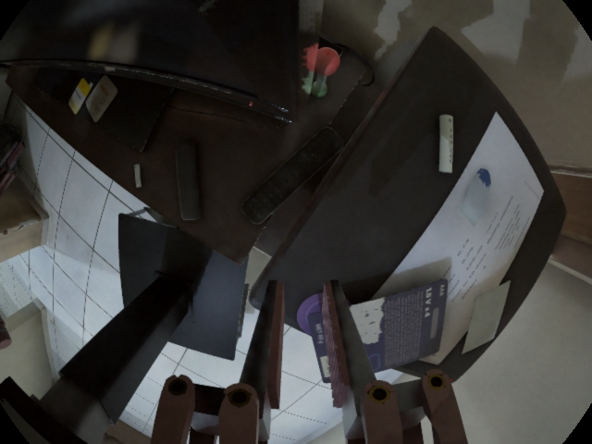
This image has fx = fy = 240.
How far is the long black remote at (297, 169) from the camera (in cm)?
38.3
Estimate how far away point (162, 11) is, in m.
0.079
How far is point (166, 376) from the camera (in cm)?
136.3
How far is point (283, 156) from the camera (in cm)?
37.7
